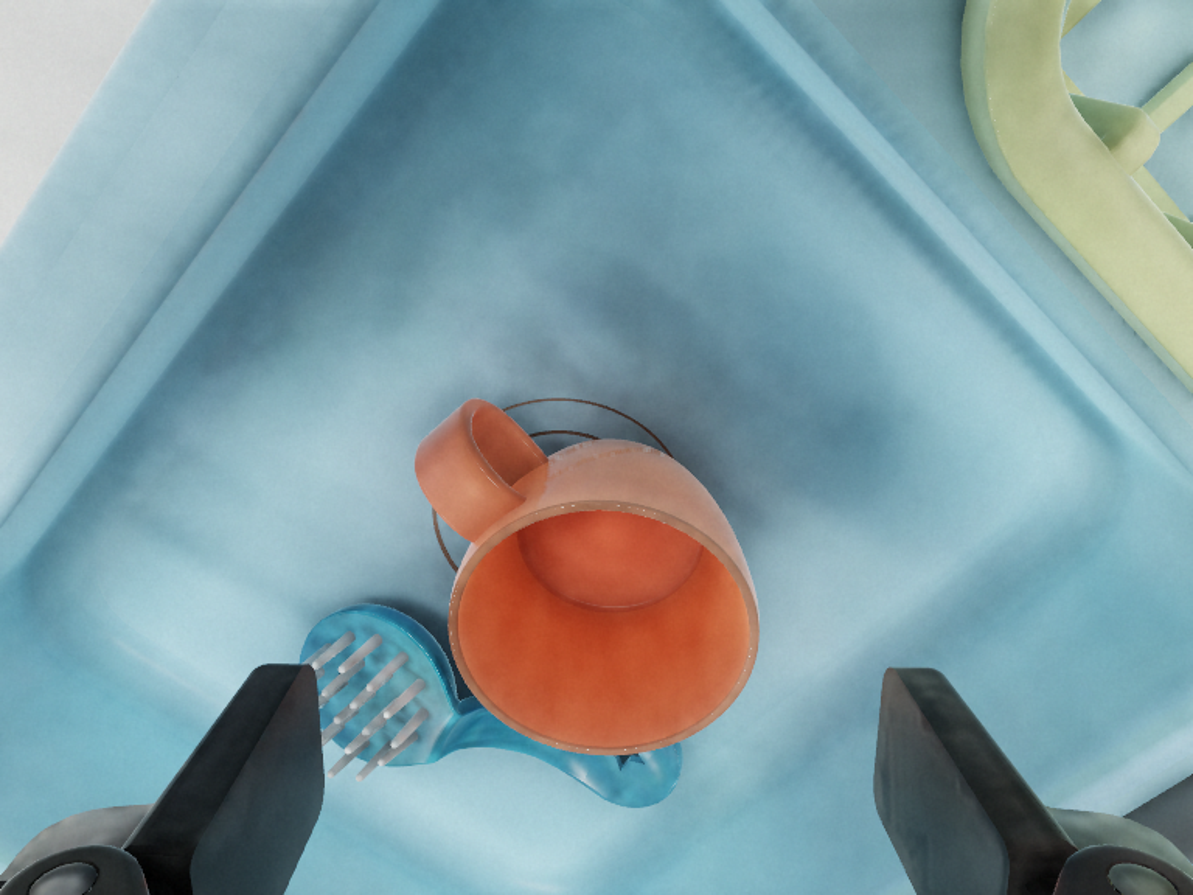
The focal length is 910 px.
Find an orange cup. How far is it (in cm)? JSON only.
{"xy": [583, 592], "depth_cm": 21.0}
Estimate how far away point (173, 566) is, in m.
0.209
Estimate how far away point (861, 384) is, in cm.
18.8
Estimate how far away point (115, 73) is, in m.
0.110
